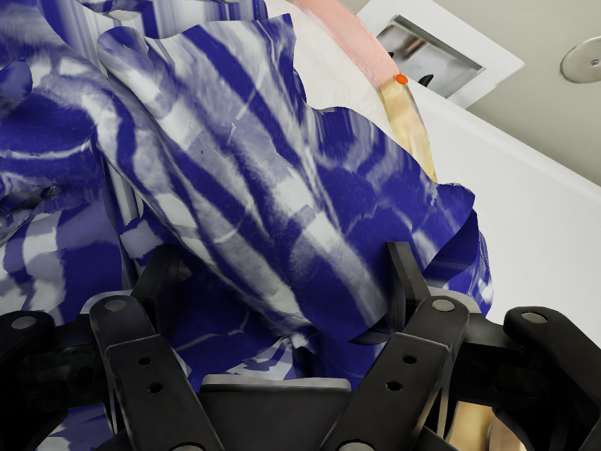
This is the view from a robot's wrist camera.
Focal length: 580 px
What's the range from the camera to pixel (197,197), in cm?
~14.6 centimetres.

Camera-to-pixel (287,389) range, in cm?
~10.9 centimetres.

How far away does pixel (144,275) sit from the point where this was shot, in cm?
~15.4 centimetres.

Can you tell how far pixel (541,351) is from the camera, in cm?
~12.0 centimetres.

